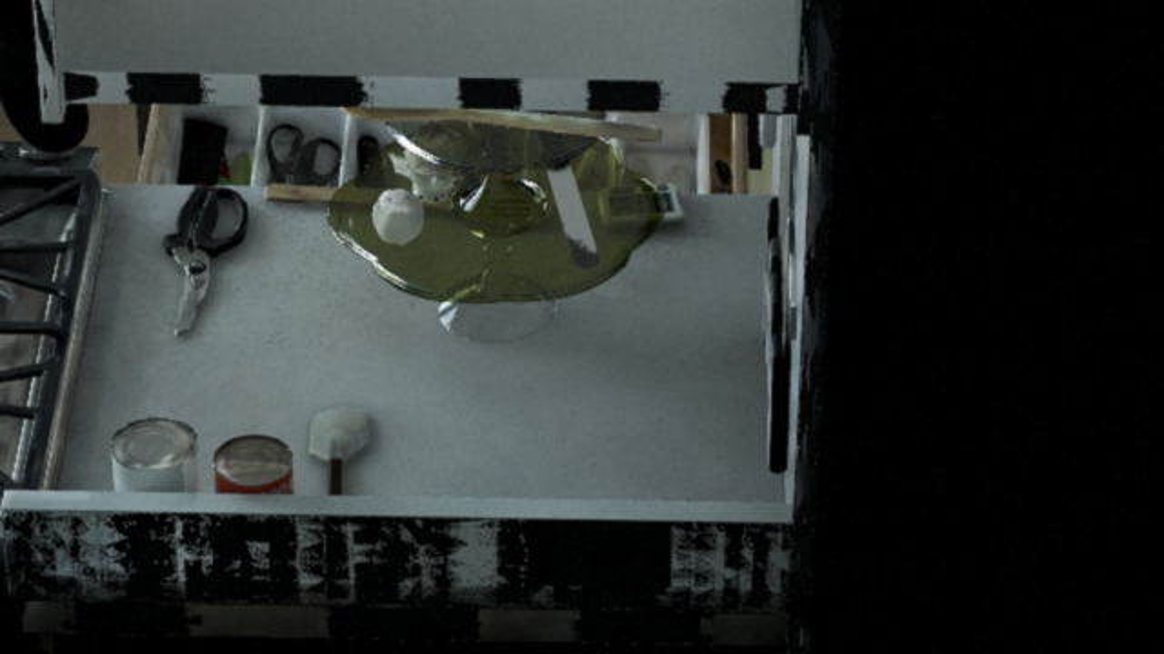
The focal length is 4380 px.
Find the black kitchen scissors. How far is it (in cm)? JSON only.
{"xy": [180, 251], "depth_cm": 424.1}
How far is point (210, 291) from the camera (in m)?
4.21
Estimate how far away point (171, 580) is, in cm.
381.5
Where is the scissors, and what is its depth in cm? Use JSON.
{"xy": [297, 173], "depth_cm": 461.7}
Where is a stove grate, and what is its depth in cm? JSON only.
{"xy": [84, 188], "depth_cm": 426.8}
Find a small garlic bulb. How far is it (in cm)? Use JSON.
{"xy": [395, 226], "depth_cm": 404.6}
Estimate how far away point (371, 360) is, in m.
4.12
